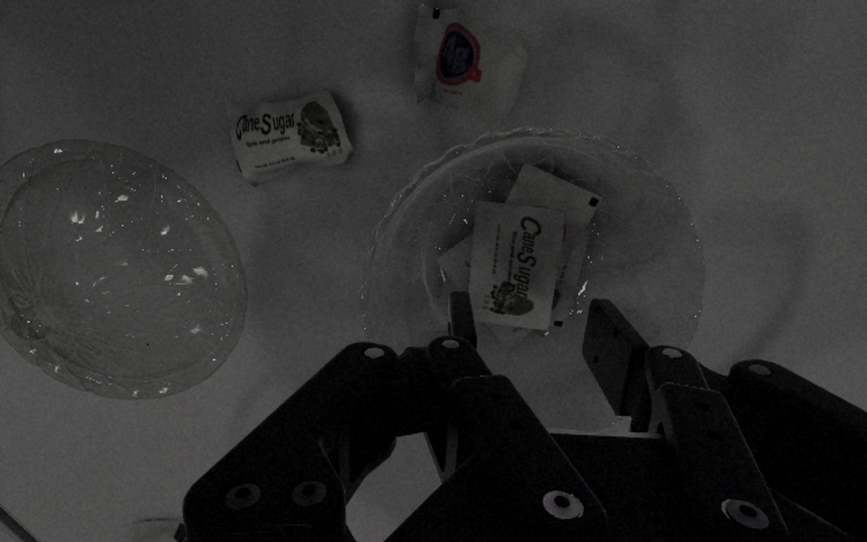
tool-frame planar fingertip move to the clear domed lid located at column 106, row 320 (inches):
6.6 left, 0.6 down
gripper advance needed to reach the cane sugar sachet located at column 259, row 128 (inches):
2.1
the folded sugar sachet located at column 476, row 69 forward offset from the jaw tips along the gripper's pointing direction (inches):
2.3
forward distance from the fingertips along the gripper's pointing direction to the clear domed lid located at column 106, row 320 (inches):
1.1
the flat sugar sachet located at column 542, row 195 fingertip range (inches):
2.2
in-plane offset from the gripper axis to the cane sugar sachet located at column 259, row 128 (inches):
4.1 left, 2.4 up
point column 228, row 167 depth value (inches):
8.5
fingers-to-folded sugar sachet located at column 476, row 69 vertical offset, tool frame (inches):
3.3 up
